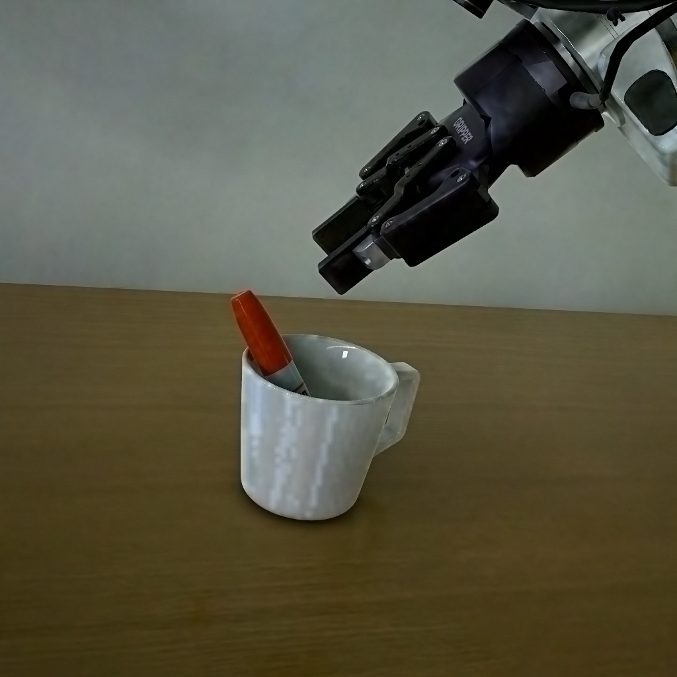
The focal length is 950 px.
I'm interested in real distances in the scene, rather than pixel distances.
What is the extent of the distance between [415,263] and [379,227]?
0.098 feet

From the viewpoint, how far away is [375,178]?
1.881 ft

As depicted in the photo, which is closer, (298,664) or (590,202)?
(298,664)

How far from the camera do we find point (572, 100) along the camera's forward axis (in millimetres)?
489

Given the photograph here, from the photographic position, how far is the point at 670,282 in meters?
1.091

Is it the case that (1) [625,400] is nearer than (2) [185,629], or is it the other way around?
(2) [185,629]

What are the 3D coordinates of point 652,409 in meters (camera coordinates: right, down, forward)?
(0.275, 0.062, 0.830)

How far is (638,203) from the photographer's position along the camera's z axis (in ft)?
3.381

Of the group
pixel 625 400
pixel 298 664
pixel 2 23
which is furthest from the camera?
pixel 625 400

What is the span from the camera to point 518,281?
1.025 m

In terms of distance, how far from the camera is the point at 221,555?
53.1 cm

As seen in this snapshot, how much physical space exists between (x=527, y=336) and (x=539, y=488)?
0.305 metres

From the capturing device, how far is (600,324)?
3.350 feet

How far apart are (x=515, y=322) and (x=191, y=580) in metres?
0.557

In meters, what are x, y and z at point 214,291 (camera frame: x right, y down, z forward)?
(-0.120, -0.045, 0.919)

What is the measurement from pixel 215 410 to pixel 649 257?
1.960 ft

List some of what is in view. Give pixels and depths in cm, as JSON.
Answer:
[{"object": "white cup", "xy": [336, 442], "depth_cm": 54.5}]

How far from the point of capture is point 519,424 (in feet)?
2.481
